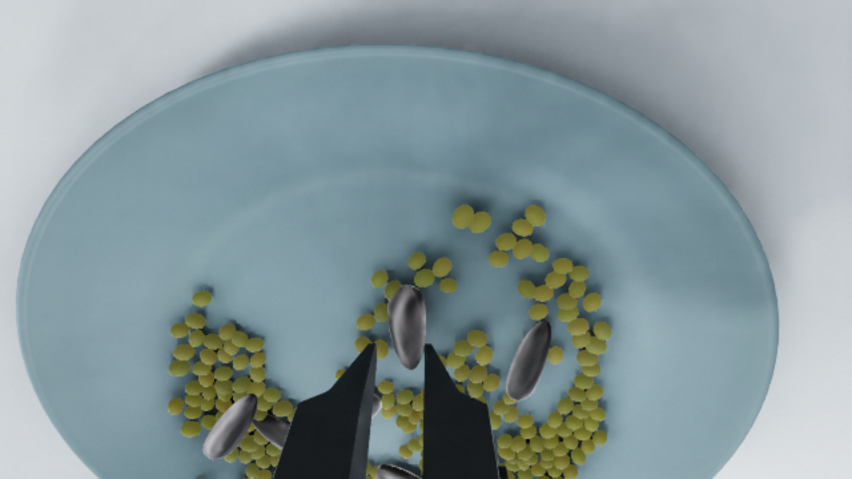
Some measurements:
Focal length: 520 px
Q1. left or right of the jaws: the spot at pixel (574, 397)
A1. right

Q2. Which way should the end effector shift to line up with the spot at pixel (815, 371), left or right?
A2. right

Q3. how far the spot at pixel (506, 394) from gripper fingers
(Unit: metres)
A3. roughly 0.036 m

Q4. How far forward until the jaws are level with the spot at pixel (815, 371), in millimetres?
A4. roughly 13 mm

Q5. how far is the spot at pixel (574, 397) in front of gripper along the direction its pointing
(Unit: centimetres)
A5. roughly 0.6 cm

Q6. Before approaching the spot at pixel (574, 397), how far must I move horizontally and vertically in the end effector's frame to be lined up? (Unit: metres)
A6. 0.049 m to the right; 0.018 m down

